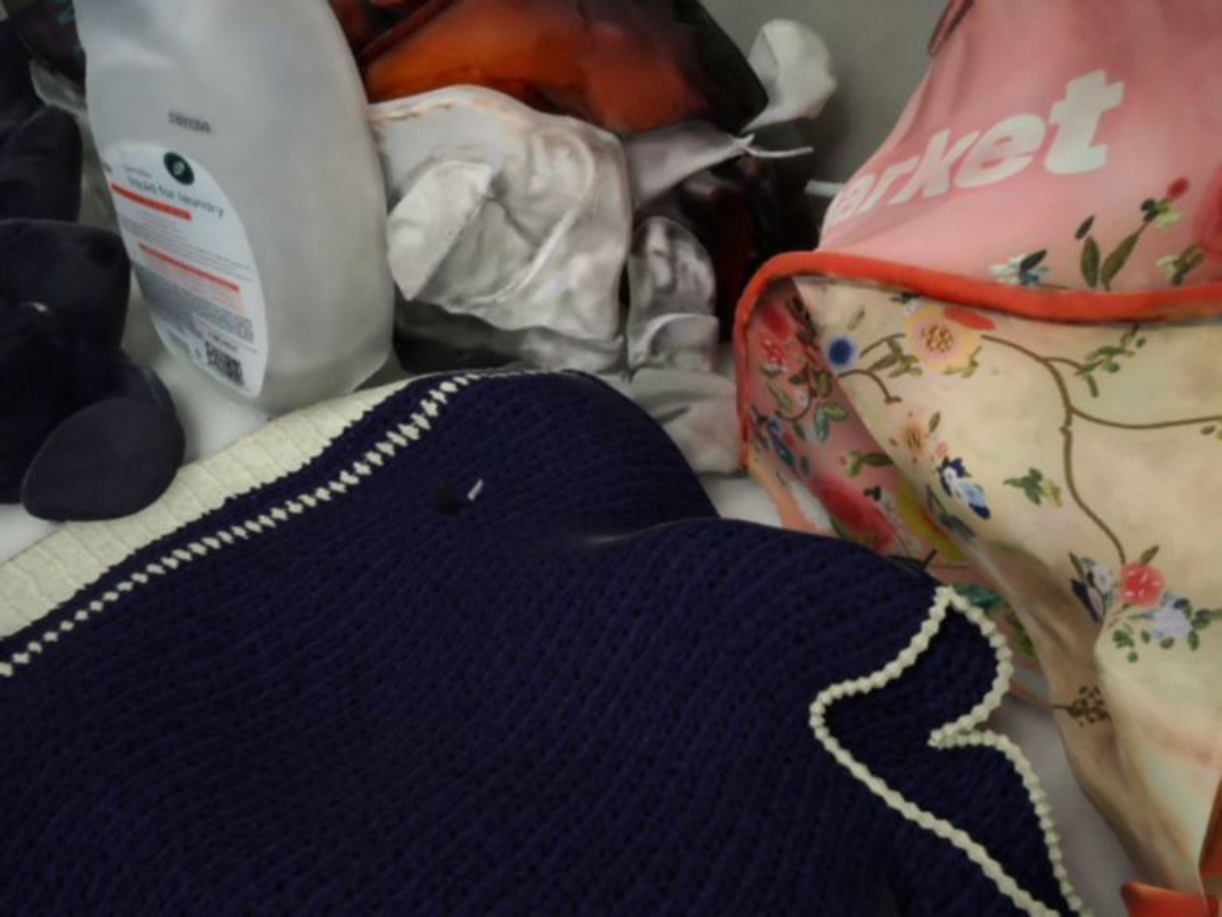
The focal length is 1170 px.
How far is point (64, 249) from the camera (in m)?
0.638
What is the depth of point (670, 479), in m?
0.596
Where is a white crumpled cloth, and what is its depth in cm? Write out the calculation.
Position in the image: (503, 210)
Endpoints: (385, 194), (631, 226)
Apparent size = √((631 − 385)² + (226 − 194)²) = 248 px
Physical size ≈ 13.7 cm
Distance = focal length × physical size / apparent size = 1170 × 13.7 / 248 = 64.6 cm
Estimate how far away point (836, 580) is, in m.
0.468
